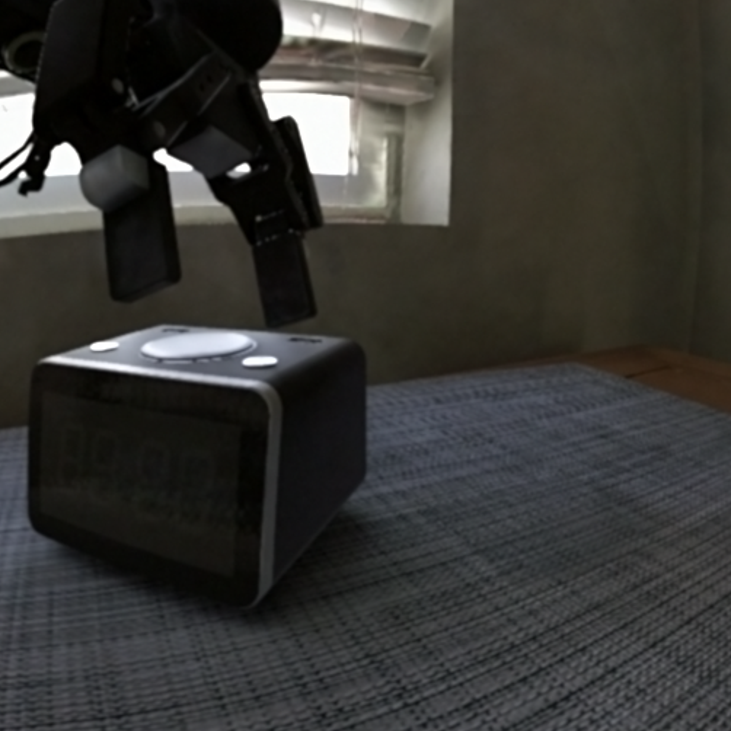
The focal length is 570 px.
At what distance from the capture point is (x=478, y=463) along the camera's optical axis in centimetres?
26.0

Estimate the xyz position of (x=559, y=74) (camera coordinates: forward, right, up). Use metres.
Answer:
(0.528, 0.202, 0.310)

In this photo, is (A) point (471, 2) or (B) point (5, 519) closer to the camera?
(B) point (5, 519)

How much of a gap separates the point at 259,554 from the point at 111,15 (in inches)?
6.01

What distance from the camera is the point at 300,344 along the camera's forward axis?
7.69 inches

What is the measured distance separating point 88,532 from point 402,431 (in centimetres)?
17.5

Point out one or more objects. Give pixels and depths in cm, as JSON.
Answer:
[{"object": "black alarm clock", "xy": [259, 439], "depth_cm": 14.2}]

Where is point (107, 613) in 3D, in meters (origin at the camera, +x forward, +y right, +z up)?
(0.145, -0.076, -0.072)

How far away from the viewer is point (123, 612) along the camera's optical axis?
0.146m

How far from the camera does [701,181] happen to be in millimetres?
712

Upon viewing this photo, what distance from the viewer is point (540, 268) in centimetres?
56.8

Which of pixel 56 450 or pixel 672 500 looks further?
pixel 672 500

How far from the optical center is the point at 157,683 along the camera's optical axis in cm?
12.0

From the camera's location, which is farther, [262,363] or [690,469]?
[690,469]

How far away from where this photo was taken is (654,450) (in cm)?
26.8

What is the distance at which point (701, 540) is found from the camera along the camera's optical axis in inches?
7.06

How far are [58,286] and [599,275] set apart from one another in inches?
21.80

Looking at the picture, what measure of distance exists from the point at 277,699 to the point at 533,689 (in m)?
0.062
